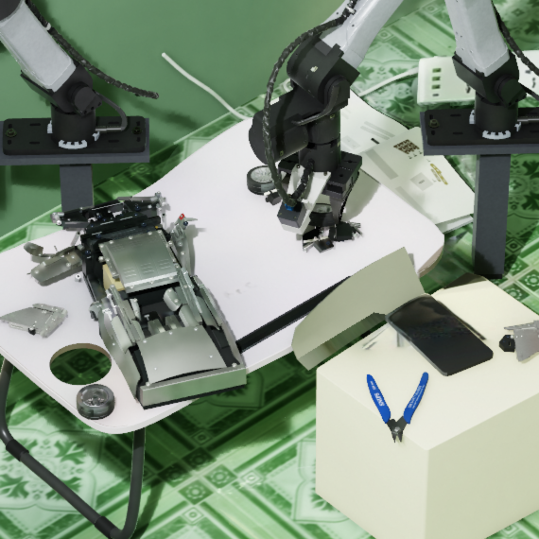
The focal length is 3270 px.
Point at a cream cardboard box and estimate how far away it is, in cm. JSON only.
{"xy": [484, 473], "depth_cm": 433.4}
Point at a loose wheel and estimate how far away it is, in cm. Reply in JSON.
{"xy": [82, 397], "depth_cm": 420.5}
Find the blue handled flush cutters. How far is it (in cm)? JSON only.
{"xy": [407, 415], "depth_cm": 425.9}
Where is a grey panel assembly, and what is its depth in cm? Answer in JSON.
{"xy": [526, 341], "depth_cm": 436.8}
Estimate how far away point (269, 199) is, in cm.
452.6
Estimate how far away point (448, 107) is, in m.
5.12
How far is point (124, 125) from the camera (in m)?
4.59
